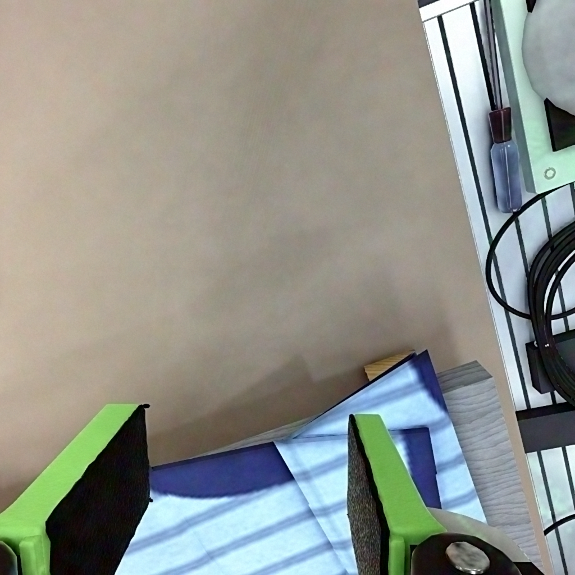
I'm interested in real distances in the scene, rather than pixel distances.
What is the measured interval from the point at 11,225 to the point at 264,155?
6.89 inches

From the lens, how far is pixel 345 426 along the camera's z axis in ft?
0.720

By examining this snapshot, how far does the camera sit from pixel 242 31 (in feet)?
0.832

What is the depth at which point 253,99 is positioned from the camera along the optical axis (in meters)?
0.265

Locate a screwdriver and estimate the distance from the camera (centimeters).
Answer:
[505,173], 40.5 centimeters

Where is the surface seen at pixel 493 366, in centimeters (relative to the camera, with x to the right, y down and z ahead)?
(15.7, 6.0, 32.3)

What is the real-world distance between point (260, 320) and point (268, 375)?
0.147 feet

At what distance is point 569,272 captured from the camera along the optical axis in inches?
17.98

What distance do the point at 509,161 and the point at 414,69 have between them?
0.191 meters

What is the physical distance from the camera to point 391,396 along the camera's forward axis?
21.5cm

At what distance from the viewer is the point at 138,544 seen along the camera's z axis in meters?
0.239

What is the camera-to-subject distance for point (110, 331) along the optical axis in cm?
30.7

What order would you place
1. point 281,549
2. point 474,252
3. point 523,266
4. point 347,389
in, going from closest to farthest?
1. point 281,549
2. point 474,252
3. point 347,389
4. point 523,266

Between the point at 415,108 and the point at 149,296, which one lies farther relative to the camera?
the point at 149,296

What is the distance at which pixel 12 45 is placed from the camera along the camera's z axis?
25.3 cm

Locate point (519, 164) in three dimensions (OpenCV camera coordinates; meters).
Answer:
(0.230, -0.123, 0.423)

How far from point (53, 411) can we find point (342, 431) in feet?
0.767

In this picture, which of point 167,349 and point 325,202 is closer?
point 325,202
